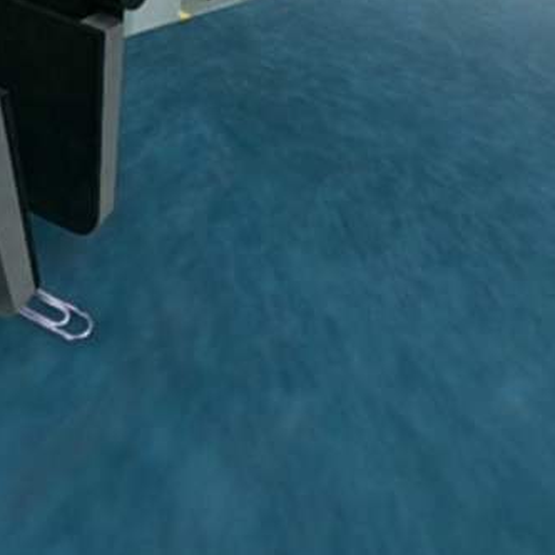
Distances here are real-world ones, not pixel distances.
pixel (400, 39) distance from pixel (345, 295): 18 cm
estimated depth of pixel (224, 450): 9 cm
dist pixel (490, 295) to pixel (427, 114): 10 cm
nearer to lens (pixel (490, 295) / pixel (400, 39)): pixel (490, 295)
pixel (427, 114) camera depth: 21 cm
